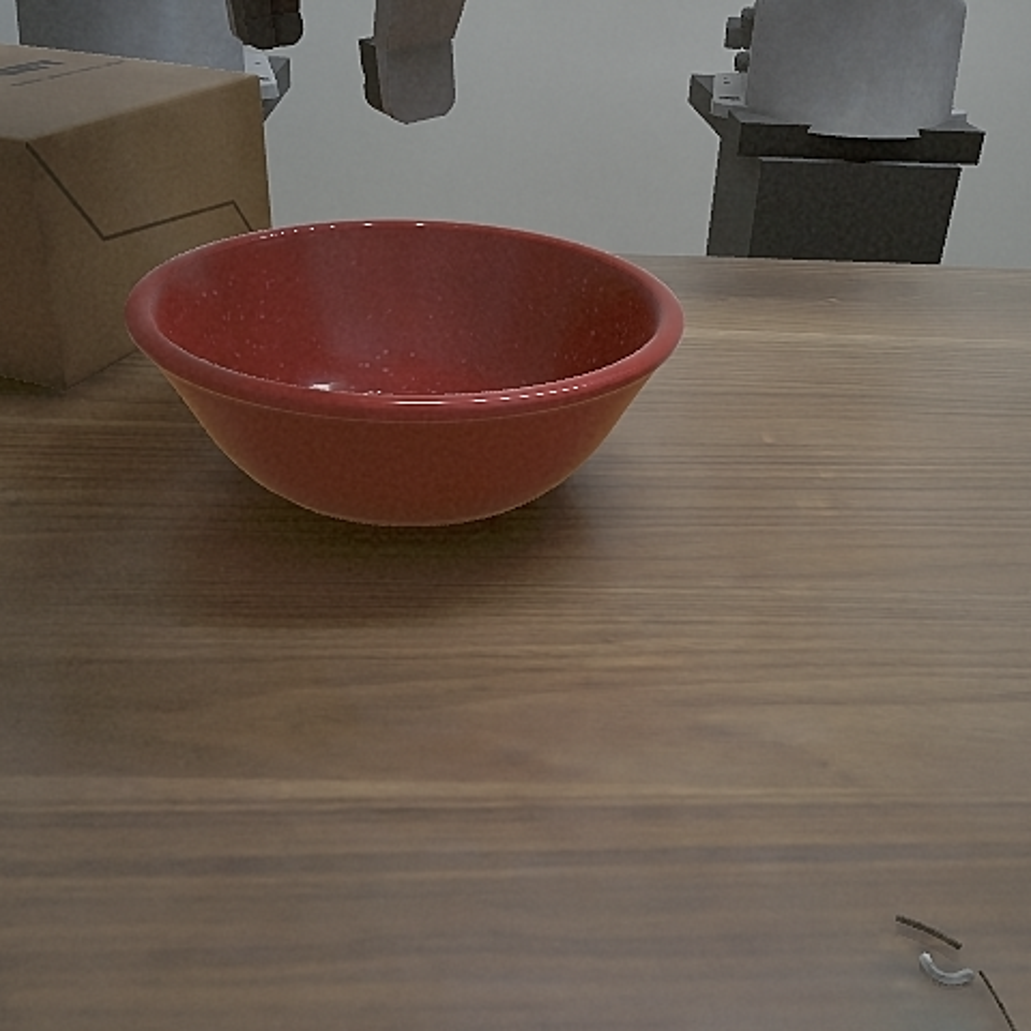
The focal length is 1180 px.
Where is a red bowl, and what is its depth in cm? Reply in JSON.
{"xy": [364, 340], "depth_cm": 41.8}
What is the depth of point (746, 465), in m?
0.387
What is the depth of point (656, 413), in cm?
42.0
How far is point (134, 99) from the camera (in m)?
0.431
